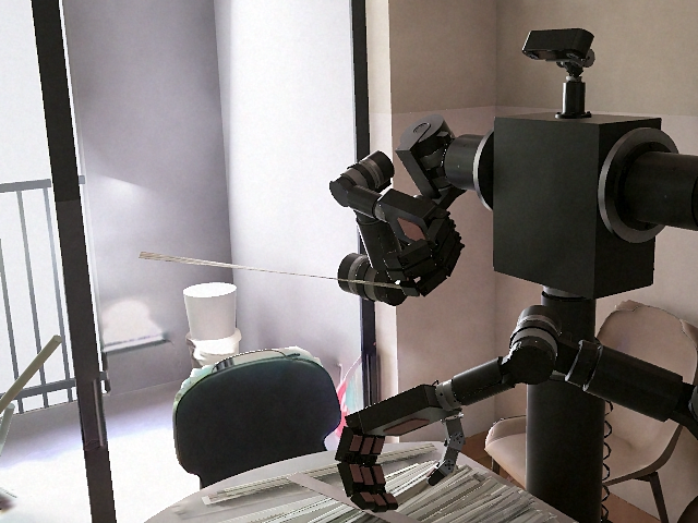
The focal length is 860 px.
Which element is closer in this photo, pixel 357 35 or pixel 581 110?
pixel 581 110

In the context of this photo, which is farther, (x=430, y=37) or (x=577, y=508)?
(x=430, y=37)

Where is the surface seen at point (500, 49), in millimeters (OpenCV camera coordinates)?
(564, -792, 3213)

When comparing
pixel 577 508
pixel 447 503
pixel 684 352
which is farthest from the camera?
pixel 684 352

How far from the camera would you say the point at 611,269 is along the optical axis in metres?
1.683

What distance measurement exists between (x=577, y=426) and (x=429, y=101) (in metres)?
1.604

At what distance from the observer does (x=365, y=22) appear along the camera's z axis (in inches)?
122.64

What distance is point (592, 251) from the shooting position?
65.12 inches

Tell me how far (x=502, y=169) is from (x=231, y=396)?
1.005 m

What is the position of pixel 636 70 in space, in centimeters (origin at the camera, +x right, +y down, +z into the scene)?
(89.2, -59.4, 267.1)

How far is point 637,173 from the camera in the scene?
1.568 meters

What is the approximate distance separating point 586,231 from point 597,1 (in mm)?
1396

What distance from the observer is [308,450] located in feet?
8.081

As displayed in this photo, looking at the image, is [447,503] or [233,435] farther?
[233,435]

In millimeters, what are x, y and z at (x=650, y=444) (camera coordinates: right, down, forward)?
(907, 549, 2589)

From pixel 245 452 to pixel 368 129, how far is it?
1.364 meters

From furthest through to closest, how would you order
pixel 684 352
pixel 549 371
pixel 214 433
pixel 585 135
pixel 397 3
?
pixel 397 3 > pixel 684 352 > pixel 214 433 > pixel 585 135 > pixel 549 371

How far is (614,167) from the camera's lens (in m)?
1.577

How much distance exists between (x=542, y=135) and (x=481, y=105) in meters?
1.567

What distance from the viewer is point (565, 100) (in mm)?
1740

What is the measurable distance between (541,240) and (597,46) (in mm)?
1285

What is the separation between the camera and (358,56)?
123.00 inches

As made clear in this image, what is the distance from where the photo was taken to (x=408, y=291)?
5.213ft
